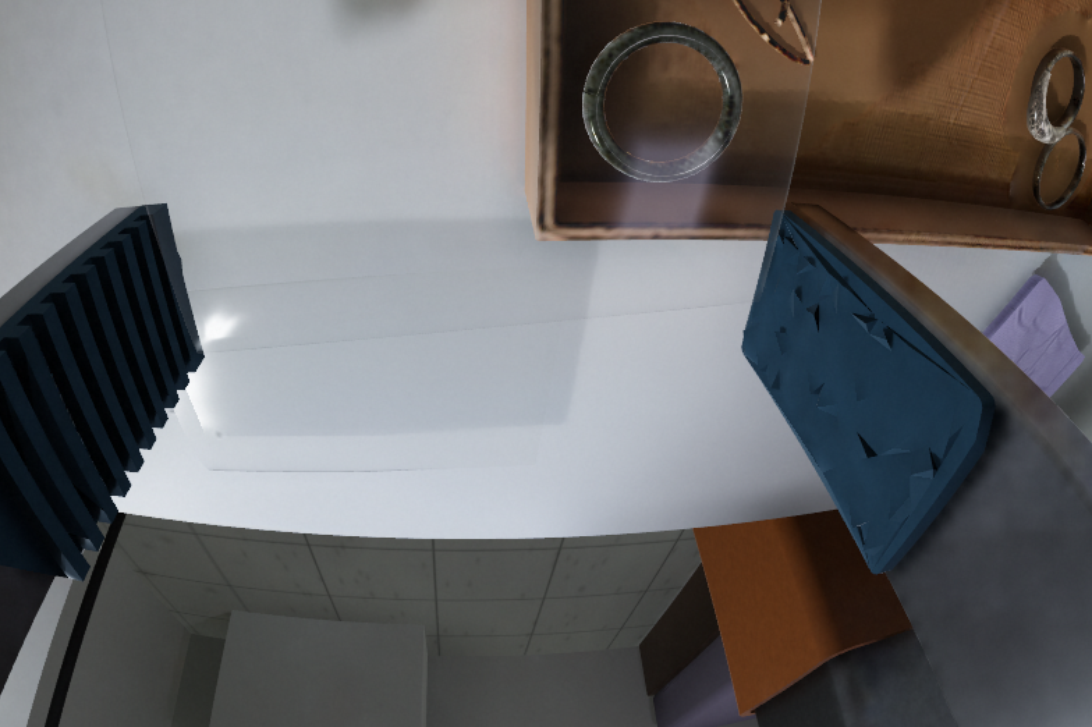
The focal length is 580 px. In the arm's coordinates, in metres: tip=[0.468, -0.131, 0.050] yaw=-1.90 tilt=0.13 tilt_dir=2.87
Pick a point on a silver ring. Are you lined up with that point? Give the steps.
Silver ring: at (1039, 130)
Where the gripper would land: (465, 183)
Gap right in the picture ≈ 0.122 m
Gap up in the picture ≈ 0.027 m
Picture right, in the arm's axes = (cos(yaw), sin(yaw)) = (cos(-1.90), sin(-1.90)) = (-0.323, -0.946)
Picture up, in the arm's axes = (-sin(yaw), cos(yaw)) = (0.946, -0.323)
Move = gap right × picture right + gap up × picture up = 0.122 × (-0.323, -0.946) + 0.027 × (0.946, -0.323) = (-0.014, -0.124) m
New position = tip + move = (0.468, -0.131) + (-0.014, -0.124) = (0.454, -0.255) m
Length of the move = √((-0.014)² + (-0.124)²) = 0.125 m
Lined up (within 0.02 m)? 0.125 ≥ 0.02, so no
